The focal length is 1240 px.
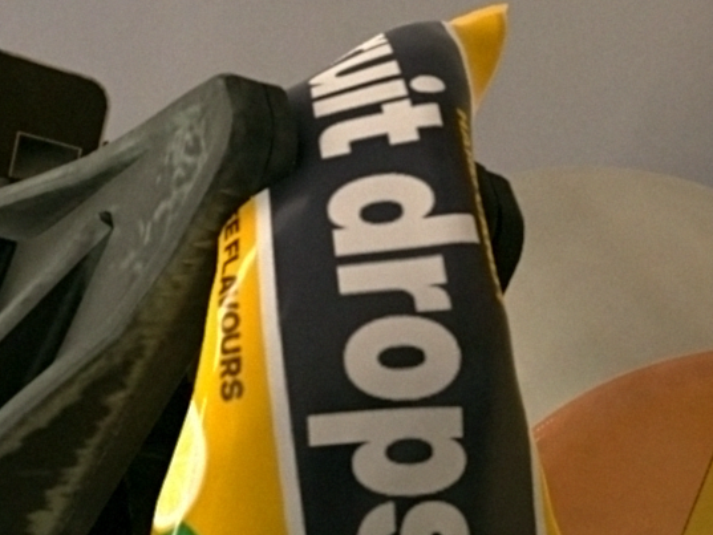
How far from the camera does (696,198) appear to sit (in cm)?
51.4

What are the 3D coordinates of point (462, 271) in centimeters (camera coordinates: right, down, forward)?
(1.0, 0.0, 11.7)

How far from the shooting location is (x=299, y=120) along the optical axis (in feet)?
0.423

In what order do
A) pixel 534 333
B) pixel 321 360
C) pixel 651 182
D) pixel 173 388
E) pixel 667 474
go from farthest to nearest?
pixel 651 182 > pixel 534 333 > pixel 667 474 > pixel 173 388 > pixel 321 360

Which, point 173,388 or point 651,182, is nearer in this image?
point 173,388

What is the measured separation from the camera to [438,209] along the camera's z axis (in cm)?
12.0

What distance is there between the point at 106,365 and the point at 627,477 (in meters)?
0.280

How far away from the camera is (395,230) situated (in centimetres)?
11.9

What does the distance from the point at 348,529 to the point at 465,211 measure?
0.107 feet

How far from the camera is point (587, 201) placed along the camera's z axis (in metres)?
0.490

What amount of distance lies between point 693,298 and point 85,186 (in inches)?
11.53

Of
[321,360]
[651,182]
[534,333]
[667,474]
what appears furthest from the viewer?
[651,182]

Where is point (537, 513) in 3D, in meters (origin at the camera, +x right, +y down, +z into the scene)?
(0.017, 0.023, 0.117)

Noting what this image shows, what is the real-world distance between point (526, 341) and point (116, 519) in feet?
0.788

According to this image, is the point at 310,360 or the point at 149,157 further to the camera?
the point at 149,157

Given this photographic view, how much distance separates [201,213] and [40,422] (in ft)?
0.104

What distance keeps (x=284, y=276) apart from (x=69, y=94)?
16.3 centimetres

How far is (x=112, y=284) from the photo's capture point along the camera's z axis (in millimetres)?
143

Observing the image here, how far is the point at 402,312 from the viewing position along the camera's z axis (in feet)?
0.381

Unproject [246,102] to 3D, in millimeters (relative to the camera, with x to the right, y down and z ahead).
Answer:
(-11, -16, 124)

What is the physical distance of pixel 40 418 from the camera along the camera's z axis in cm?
13.5

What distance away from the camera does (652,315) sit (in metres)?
0.402

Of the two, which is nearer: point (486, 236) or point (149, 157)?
point (486, 236)
